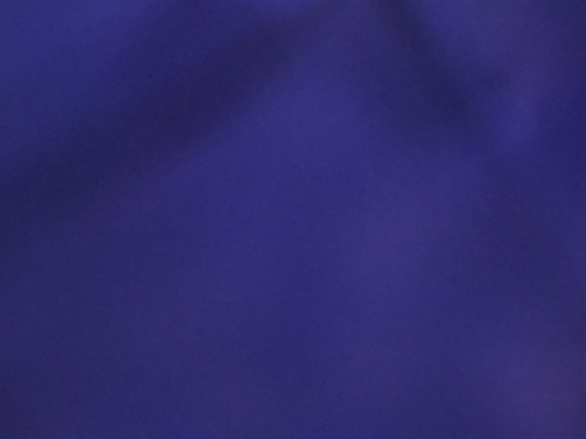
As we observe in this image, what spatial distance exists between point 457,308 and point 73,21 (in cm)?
47.0

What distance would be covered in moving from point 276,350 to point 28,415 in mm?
236

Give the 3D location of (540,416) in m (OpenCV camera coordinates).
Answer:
(0.234, 0.187, 3.601)

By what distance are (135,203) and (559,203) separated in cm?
39.8

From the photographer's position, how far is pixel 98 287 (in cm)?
345.7

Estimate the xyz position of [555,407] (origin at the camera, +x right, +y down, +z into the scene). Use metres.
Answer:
(0.249, 0.178, 3.601)

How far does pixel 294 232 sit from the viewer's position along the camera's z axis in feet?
11.403

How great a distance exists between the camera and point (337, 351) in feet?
11.586

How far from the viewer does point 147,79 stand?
11.117ft

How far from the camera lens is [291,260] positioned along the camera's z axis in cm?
348.6

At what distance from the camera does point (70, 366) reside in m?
3.482

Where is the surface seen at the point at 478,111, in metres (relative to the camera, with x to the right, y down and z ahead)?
(0.169, -0.098, 3.466)

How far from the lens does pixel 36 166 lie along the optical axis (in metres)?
3.399

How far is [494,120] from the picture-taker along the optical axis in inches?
136.72

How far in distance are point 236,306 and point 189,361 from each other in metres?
0.068

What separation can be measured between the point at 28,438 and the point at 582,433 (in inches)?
20.90

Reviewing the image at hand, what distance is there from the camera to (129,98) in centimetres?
339.2

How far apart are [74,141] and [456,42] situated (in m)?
0.356
